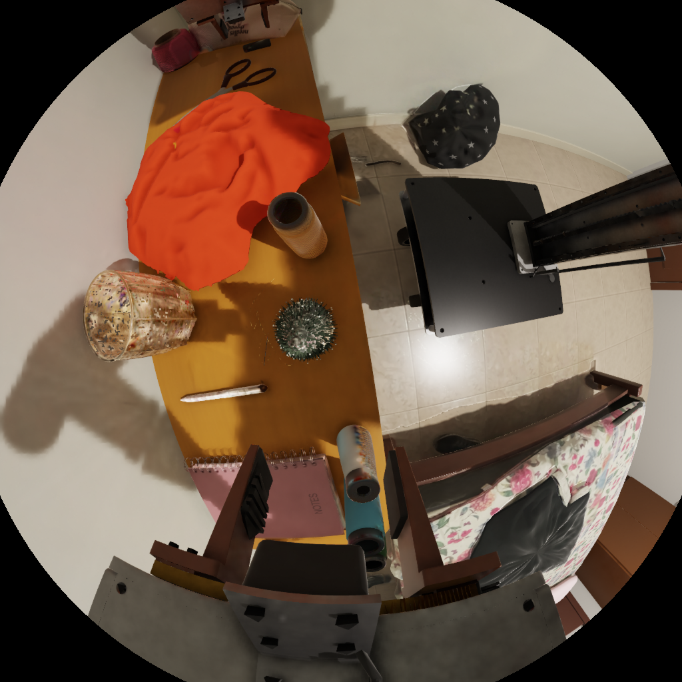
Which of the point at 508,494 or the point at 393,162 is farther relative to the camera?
the point at 393,162

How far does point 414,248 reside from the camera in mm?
733

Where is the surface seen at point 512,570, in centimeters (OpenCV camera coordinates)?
(75.2, 100.6, 62.3)

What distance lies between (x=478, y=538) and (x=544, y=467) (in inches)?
13.87

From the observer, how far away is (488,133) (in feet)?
2.373

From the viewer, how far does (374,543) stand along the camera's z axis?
0.686ft

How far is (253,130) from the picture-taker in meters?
0.206

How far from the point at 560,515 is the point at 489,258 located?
3.477 feet

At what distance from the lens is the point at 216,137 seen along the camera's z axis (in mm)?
212

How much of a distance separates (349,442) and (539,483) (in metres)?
0.884

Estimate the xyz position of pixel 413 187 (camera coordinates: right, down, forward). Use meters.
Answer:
(0.206, -0.437, 0.625)

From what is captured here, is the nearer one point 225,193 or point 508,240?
point 225,193

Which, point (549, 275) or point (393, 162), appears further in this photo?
point (393, 162)

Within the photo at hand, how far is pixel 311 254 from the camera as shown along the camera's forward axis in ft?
0.834

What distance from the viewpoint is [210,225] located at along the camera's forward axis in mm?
223

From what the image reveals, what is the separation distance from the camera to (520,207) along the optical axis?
0.622 metres

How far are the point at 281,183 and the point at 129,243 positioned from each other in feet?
0.726
